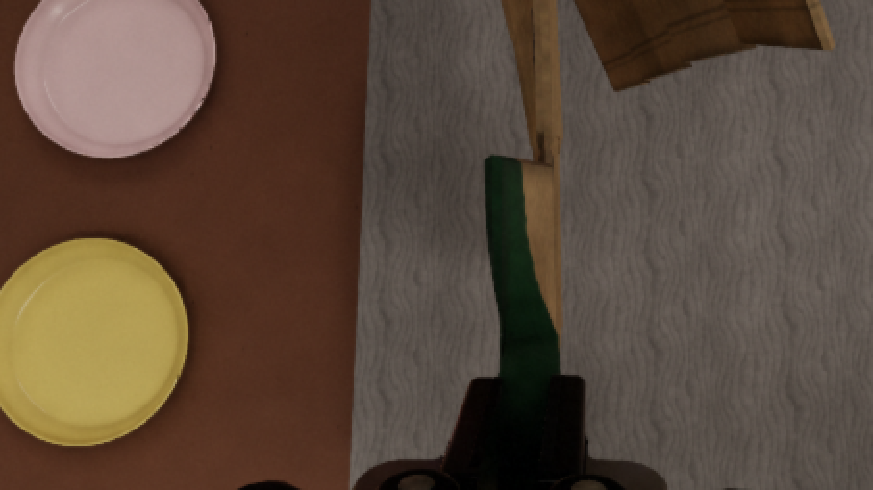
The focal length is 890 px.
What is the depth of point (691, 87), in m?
0.73
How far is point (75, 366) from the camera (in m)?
0.81
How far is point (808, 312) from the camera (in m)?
0.70
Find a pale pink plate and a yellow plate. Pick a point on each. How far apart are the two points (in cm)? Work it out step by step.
Pale pink plate: at (133, 41), depth ~ 85.6 cm
Yellow plate: at (122, 319), depth ~ 81.8 cm
Offset across the image ~ 26.6 cm
Depth offset = 85.6 - 81.8 = 3.8 cm
Distance = sqrt(offset across the image**2 + depth offset**2) = sqrt(26.6**2 + 3.8**2) = 26.9 cm
